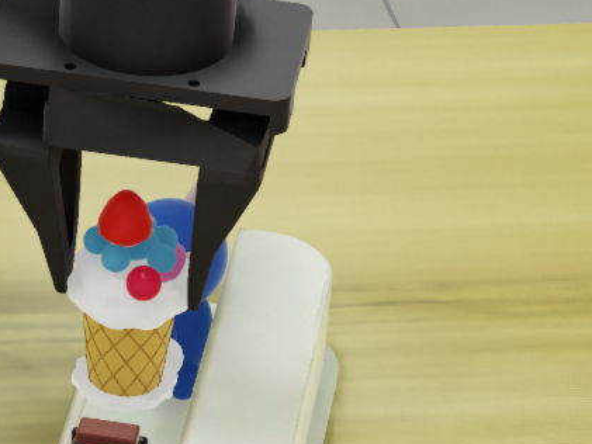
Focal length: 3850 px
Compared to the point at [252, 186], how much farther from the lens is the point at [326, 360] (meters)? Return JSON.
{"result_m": 0.20}
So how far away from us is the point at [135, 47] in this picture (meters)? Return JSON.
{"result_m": 1.22}
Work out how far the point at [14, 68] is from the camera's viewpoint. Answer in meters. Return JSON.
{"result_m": 1.22}
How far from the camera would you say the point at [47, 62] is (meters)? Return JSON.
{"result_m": 1.23}
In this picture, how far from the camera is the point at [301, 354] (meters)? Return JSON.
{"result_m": 1.37}
